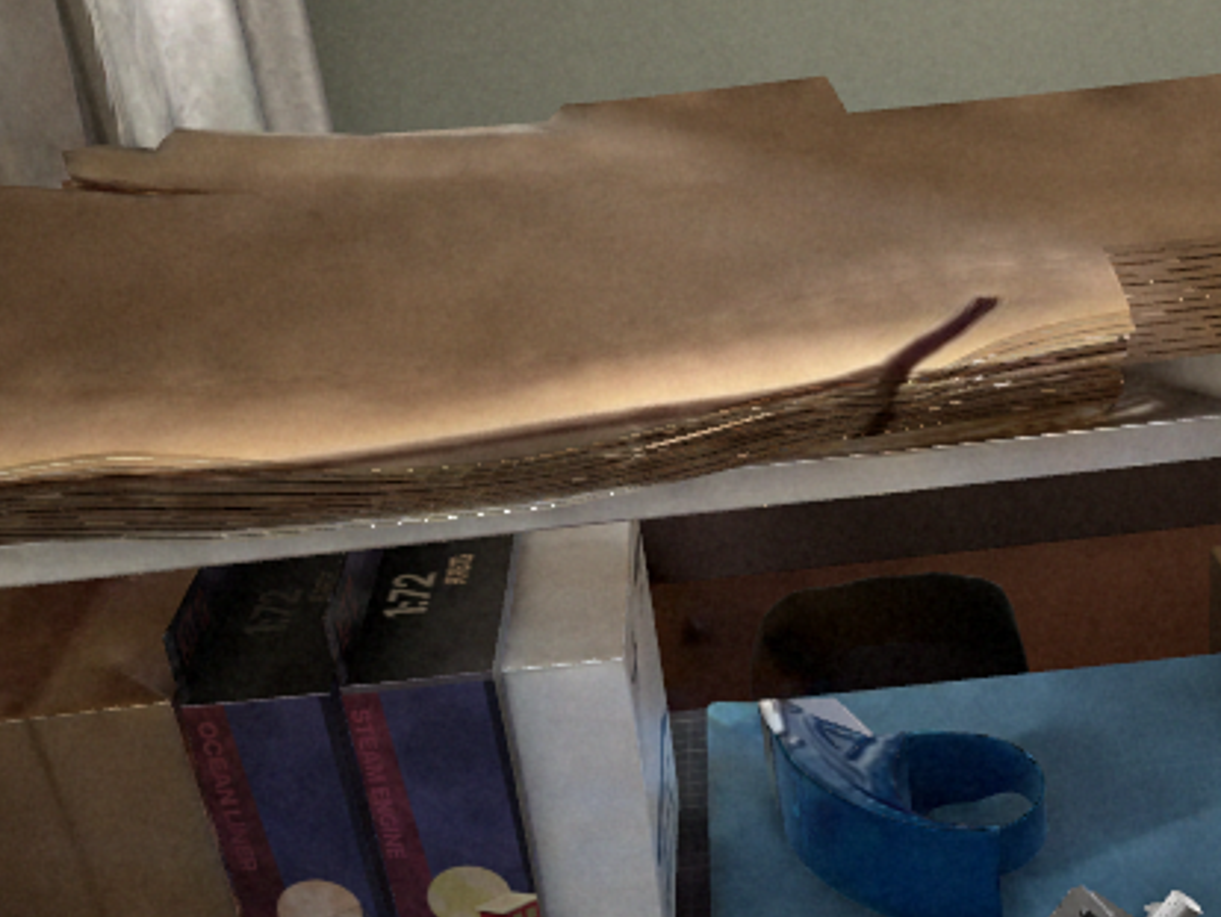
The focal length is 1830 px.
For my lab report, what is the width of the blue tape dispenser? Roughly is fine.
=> ~9 centimeters
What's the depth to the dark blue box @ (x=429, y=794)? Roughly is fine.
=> ~72 centimeters
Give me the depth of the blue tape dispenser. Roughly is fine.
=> ~84 centimeters
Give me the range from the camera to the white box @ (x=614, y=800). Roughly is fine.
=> ~74 centimeters
